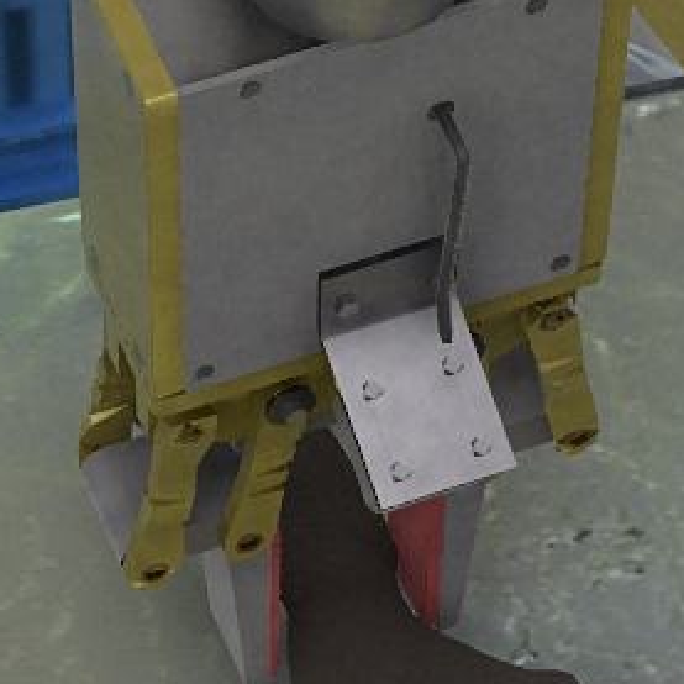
Estimate depth: the spot at pixel (487, 117). Use cm. Just the number.
85.2
The spot at pixel (90, 183) — depth, in cm? Just the number.
87.9
how much behind the spot at pixel (201, 1) is the spot at pixel (309, 574)
Use cm. Just the number.
17.6
